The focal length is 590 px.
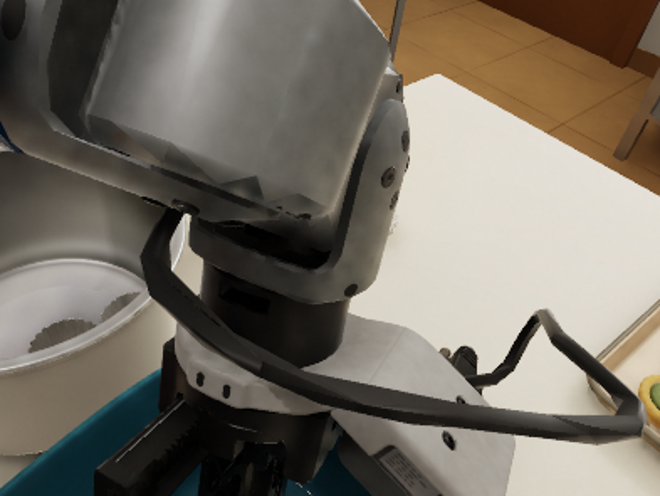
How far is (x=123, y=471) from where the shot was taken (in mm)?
165

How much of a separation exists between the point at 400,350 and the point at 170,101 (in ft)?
0.40

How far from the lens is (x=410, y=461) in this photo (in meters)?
0.17

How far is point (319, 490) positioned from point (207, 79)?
34.7 centimetres

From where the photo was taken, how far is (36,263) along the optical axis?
20.04 inches

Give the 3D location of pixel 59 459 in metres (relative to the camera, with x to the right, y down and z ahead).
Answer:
(-0.140, 0.110, 0.307)

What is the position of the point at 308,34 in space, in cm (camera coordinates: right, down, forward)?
(-0.4, -3.7, 10.3)

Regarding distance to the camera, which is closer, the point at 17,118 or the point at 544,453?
the point at 17,118

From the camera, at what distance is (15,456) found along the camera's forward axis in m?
0.39

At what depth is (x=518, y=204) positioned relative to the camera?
2.149 feet

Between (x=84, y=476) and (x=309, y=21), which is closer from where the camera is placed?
(x=309, y=21)

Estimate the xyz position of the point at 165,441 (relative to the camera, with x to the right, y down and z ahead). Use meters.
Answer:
(-0.050, 0.059, 0.180)

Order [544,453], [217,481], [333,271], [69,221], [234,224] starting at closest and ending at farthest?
1. [234,224]
2. [333,271]
3. [217,481]
4. [544,453]
5. [69,221]

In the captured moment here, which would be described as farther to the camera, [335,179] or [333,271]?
[333,271]

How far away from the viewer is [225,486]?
0.21 meters

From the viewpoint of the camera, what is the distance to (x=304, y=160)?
10.9cm

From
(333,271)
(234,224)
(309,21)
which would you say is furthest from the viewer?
(333,271)

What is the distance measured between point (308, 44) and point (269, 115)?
0.01 metres

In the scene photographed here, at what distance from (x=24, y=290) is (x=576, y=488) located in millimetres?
454

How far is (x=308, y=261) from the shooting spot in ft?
0.57

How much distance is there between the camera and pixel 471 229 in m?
0.61

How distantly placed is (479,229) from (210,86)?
0.55 meters

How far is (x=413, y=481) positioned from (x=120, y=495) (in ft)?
0.27
